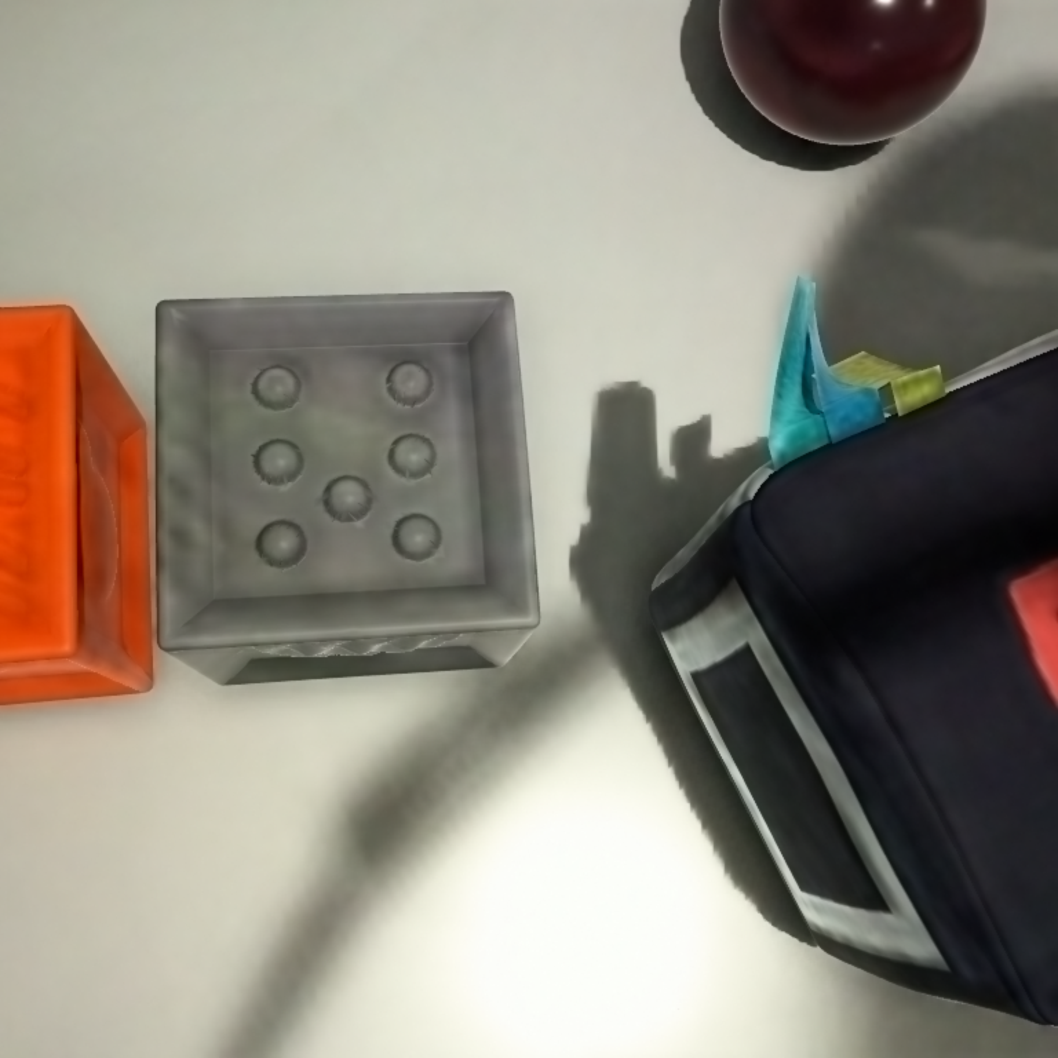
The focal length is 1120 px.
Width of the grey building block at x=371, y=553 please.
A. 5.5 centimetres
B. 19.3 centimetres
C. 36.3 centimetres
D. 10.3 centimetres
A
